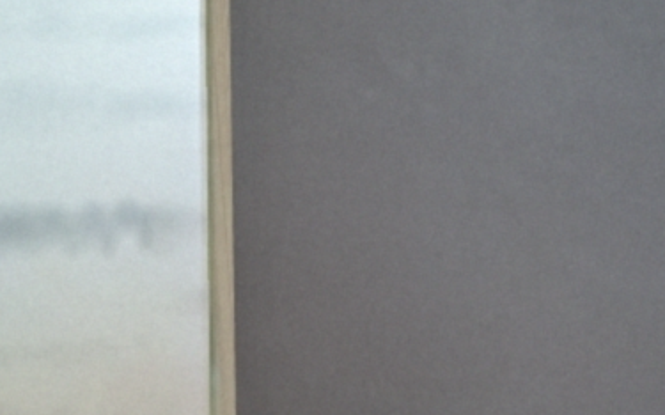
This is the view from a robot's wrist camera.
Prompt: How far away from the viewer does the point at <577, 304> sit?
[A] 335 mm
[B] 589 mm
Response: A

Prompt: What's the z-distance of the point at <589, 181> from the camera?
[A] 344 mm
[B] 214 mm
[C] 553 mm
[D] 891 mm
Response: A

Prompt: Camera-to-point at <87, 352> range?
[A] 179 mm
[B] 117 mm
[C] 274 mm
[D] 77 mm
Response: B

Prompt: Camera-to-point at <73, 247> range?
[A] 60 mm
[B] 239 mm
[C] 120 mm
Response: C

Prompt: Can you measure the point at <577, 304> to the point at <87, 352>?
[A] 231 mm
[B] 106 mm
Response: A

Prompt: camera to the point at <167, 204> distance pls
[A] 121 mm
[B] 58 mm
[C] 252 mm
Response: A

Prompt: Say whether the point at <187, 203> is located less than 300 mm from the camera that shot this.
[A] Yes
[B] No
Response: A

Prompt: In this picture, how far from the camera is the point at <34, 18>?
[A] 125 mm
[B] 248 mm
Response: A

